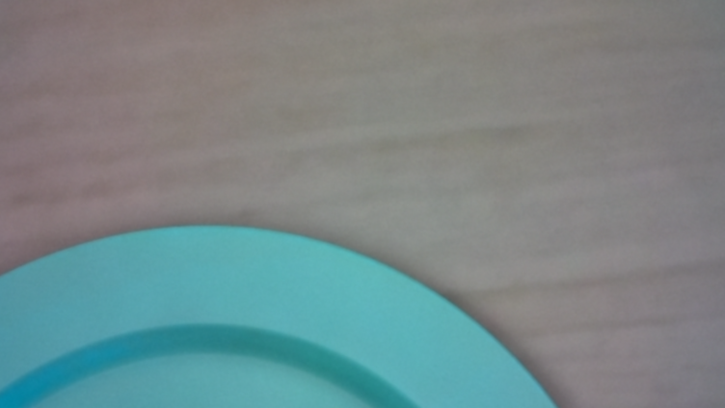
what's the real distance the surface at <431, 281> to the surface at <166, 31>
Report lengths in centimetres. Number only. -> 12.8
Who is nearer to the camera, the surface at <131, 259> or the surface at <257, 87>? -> surface at <131, 259>
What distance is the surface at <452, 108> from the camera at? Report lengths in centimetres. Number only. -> 27.3
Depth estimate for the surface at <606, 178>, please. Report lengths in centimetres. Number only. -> 26.6
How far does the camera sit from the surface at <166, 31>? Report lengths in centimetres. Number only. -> 28.0
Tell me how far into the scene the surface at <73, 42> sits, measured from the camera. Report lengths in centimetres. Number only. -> 27.8
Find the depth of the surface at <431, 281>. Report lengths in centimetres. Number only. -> 25.2
